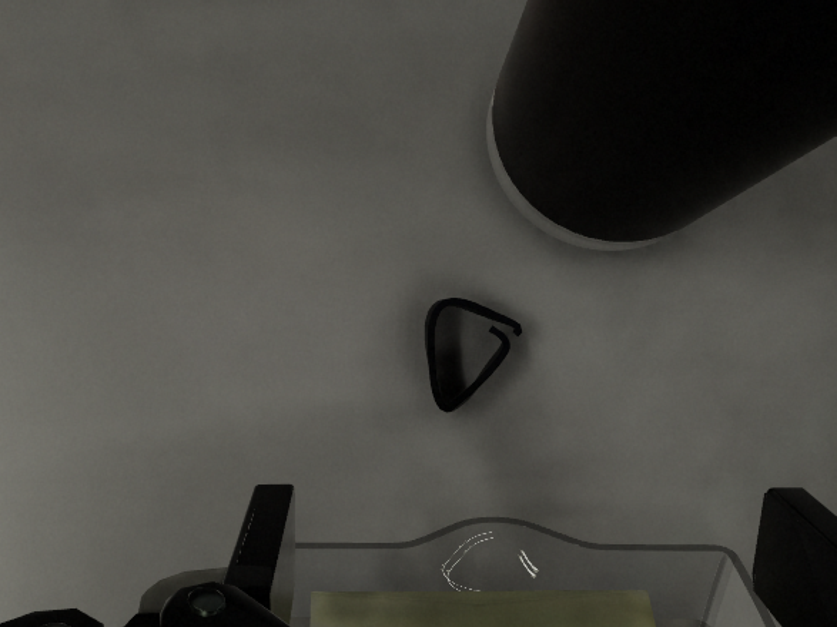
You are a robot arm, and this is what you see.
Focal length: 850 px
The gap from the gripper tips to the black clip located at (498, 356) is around 72 mm.
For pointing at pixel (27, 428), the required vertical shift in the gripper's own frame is down.
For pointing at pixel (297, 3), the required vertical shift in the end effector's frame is up.
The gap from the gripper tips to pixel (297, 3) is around 170 mm.
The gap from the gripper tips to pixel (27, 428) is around 150 mm.
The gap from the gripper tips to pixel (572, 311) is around 96 mm.
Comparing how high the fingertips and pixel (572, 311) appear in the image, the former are lower.
